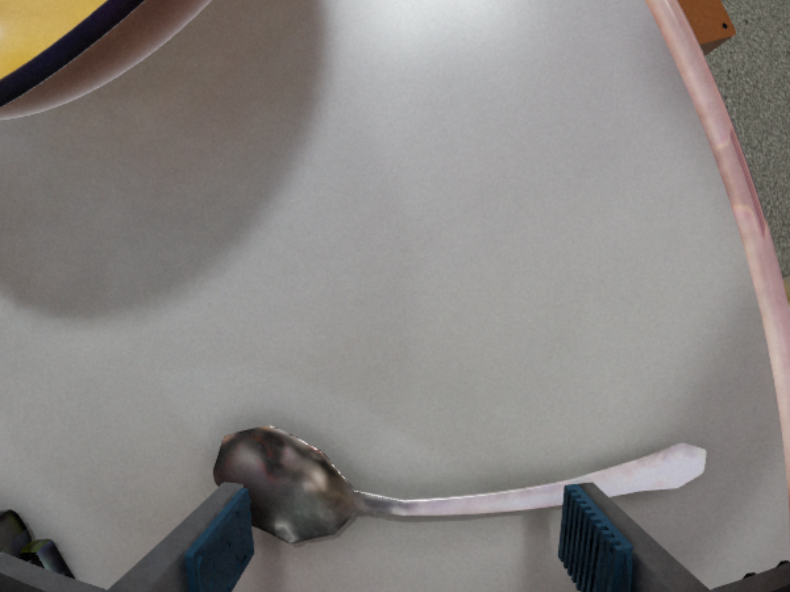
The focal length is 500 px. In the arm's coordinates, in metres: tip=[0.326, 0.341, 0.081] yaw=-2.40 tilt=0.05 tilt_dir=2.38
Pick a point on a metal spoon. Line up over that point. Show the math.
Metal spoon: pixel (295, 508)
Going straight down, the gripper lands at: (407, 475)
Offset right in the picture ≈ -0.040 m
Offset up in the picture ≈ -0.014 m
Picture right, in the arm's axes = (cos(yaw), sin(yaw)) = (cos(-2.40), sin(-2.40)) = (-0.737, -0.675)
Picture up, in the arm's axes = (-sin(yaw), cos(yaw)) = (0.675, -0.737)
Move = offset right × picture right + offset up × picture up = -0.040 × (-0.737, -0.675) + (-0.014) × (0.675, -0.737) = (0.020, 0.037) m
Goal = tip + move = (0.326, 0.341) + (0.020, 0.037) = (0.346, 0.378) m
Distance to move = √(0.020² + 0.037²) = 0.042 m
Lined up already (within 0.02 m)? 0.042 ≥ 0.02, so no
